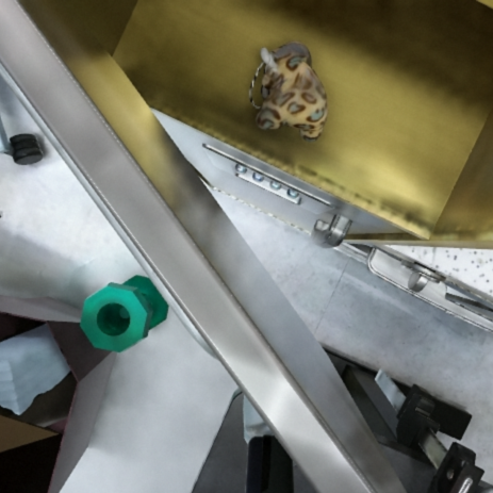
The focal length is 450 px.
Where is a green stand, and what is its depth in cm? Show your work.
Location: (126, 318)
Edges: (104, 286), (140, 340)
Size in pixels = √((140 - 104)² + (340 - 286)²) = 65 px
Actual size ≈ 12.4 cm
Depth = focal length × actual size / size in pixels = 450 × 12.4 / 65 = 85.8 cm
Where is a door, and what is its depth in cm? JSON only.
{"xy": [111, 173], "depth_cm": 7.7}
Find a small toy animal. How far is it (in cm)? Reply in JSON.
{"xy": [300, 108], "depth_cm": 27.8}
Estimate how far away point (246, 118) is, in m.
0.317
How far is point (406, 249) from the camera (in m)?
0.509
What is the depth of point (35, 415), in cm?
73.1
